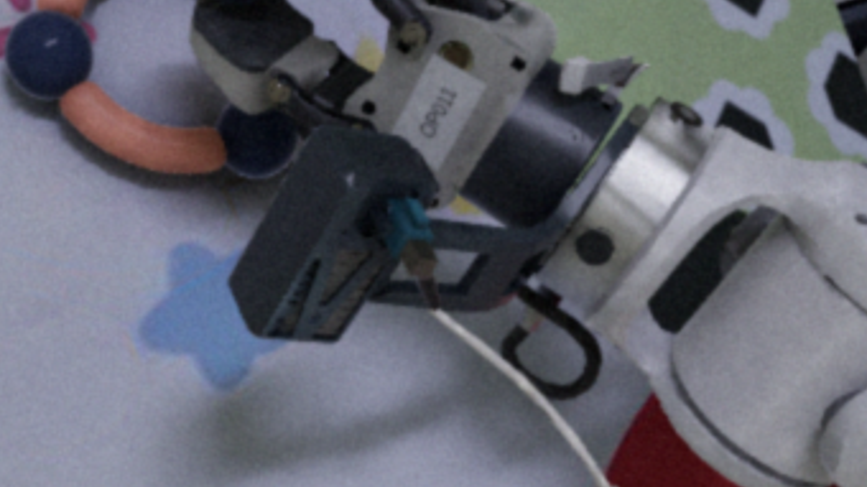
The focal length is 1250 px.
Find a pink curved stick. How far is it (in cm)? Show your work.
Location: (164, 149)
Opposite edges: (58, 102), (223, 165)
Size in the image = √((223 - 58)² + (165 - 102)²) = 177 px
True size ≈ 7.1 cm
Depth = focal length · true size / size in the image = 1250 · 7.1 / 177 = 50.1 cm
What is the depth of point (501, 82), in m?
0.410
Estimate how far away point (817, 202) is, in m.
0.388
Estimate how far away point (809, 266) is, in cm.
38.9
